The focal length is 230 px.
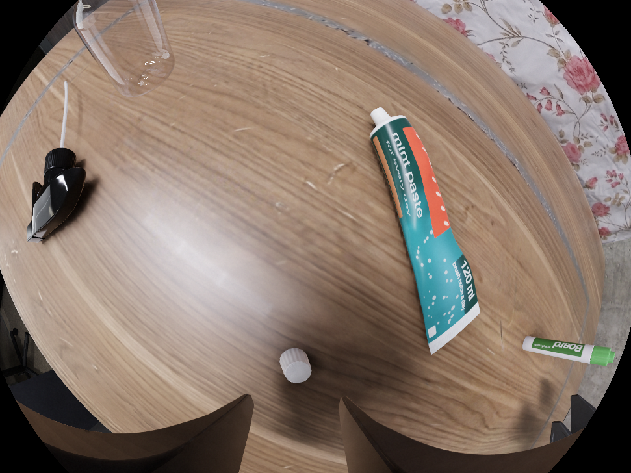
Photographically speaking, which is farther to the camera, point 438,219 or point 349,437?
point 438,219

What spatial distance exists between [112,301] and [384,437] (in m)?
0.17

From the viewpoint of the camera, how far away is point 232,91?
148mm

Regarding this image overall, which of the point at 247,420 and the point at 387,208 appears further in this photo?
the point at 387,208

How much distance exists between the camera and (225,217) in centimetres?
13.4

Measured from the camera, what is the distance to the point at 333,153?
15.3 cm

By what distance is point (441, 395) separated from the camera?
141 millimetres

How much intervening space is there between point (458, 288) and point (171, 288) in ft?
0.65

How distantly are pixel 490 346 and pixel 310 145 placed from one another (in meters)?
0.24

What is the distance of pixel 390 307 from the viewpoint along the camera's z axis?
14.4 cm

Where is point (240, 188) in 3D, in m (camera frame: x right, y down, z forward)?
(-0.048, -0.031, 0.139)

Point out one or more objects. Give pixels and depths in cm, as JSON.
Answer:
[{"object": "clear dispenser bottle", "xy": [138, 51], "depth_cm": 9.0}]

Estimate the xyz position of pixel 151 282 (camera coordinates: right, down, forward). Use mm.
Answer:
(-105, 29, 119)

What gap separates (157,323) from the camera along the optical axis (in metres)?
0.12

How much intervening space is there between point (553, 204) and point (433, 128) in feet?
0.87

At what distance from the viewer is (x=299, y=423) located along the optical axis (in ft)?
0.40

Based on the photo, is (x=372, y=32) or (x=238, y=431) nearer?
(x=238, y=431)

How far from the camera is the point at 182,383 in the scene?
0.368ft
